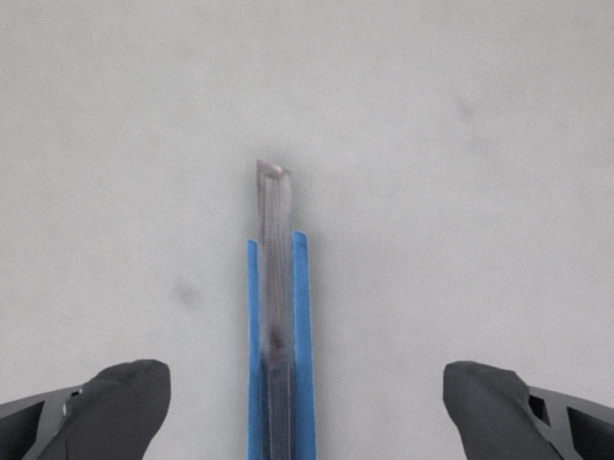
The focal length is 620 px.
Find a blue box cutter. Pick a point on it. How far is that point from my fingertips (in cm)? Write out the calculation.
Where the fingertips would meet: pixel (295, 405), depth ≈ 11.6 cm
Blue box cutter: pixel (288, 327), depth ≈ 17.7 cm
Ahead = object depth - fingertip depth = 17.7 - 11.6 = 6.1 cm
Right of the fingertips ≈ -0.3 cm
Down from the fingertips ≈ -0.5 cm
Straight-line distance = √(ahead² + right² + down²) = √(6.1² + (-0.3)² + (-0.5)²) = 6.1 cm
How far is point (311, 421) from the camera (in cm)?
17.4
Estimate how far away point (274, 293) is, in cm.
17.7
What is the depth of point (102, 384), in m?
0.09
